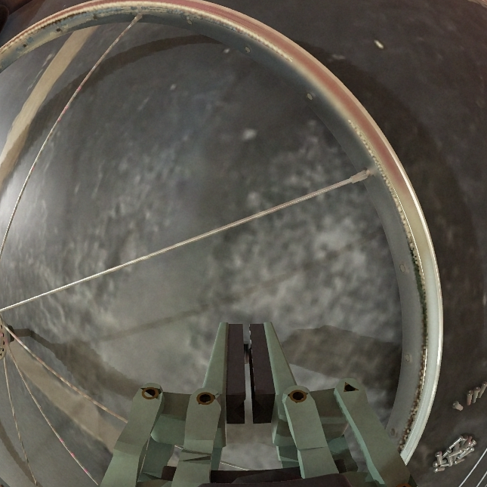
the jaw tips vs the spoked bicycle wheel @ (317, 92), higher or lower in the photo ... lower
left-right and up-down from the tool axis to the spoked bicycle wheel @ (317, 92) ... right by 3.8 centimetres, then up by 13.2 centimetres
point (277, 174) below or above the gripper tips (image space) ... above
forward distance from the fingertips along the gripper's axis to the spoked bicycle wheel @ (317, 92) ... 1.9 centimetres
